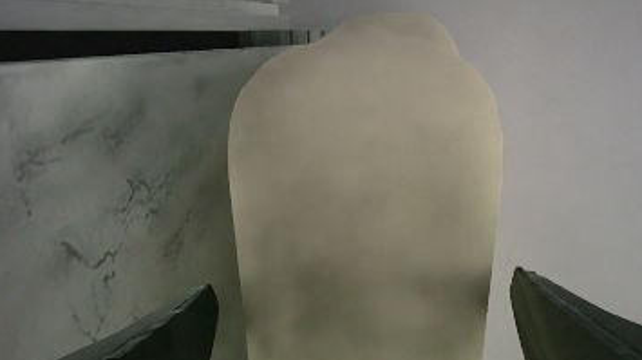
Of the cream pillow seen at (400, 284) and pixel (37, 274), the one sitting further away is pixel (37, 274).
The range from the camera to pixel (369, 53) is 4.9 in.
From the viewpoint of this photo, pixel (49, 66) is 6.0 in away.
The depth of pixel (297, 203) is 4.7 in.
Pixel (377, 111) has a depth from the camera of 4.5 in.
Along the camera's viewing axis, pixel (326, 250) is 4.8 in out.
In this image, the depth of pixel (111, 165) is roughly 7.0 in.
